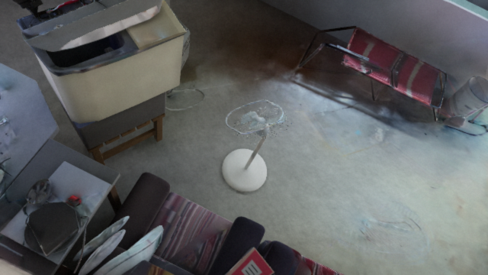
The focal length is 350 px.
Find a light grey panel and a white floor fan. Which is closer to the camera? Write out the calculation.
Light grey panel: pixel (91, 18), depth ≈ 161.8 cm
White floor fan: pixel (251, 175), depth ≈ 285.0 cm
Depths: 161.8 < 285.0
Closer to the camera: light grey panel
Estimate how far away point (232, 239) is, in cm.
210.1
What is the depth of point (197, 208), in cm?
228.8
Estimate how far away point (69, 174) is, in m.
1.790
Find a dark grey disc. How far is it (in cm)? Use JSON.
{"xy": [32, 245], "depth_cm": 158.0}
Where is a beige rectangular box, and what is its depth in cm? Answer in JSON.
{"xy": [141, 34], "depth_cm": 174.3}
